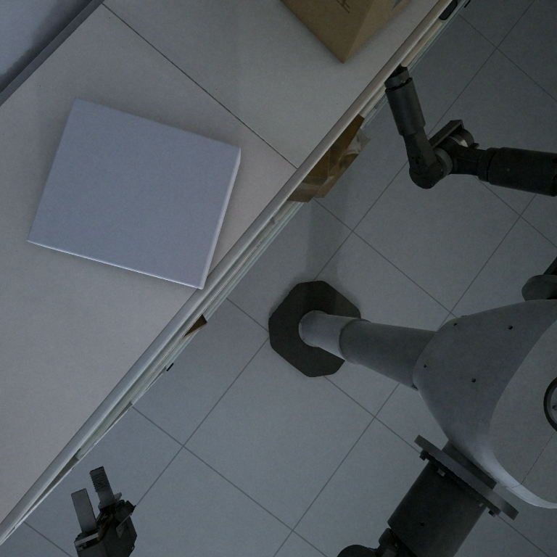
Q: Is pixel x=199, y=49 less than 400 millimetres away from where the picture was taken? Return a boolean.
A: false
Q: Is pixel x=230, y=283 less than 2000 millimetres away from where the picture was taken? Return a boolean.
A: true
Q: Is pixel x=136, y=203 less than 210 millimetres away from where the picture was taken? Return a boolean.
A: false
